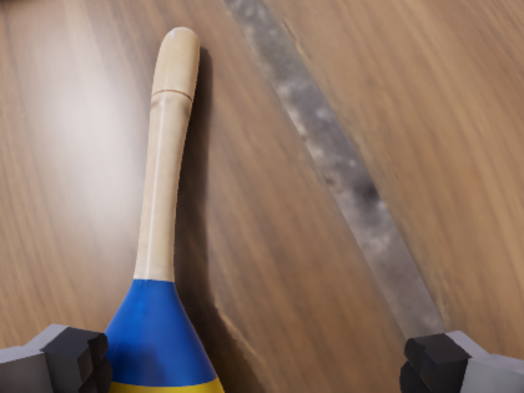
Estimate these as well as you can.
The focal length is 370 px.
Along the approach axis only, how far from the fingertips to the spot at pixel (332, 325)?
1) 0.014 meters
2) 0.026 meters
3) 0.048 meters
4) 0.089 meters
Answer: 3
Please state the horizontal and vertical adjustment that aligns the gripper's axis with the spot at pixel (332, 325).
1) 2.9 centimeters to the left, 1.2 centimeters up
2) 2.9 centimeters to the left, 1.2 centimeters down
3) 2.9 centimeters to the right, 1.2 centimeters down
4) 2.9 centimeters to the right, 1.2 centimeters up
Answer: 3
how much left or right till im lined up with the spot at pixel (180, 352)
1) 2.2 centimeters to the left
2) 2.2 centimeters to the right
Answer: 1
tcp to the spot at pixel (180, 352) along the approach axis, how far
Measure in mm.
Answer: 13 millimeters
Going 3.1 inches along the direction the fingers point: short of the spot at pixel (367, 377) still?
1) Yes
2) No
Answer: 2
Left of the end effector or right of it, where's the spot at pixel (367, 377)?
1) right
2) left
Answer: 1
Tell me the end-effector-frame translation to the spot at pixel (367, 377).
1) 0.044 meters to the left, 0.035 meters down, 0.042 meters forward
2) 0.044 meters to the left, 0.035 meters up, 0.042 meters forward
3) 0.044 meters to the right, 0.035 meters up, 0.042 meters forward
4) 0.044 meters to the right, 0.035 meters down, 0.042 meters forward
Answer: 4
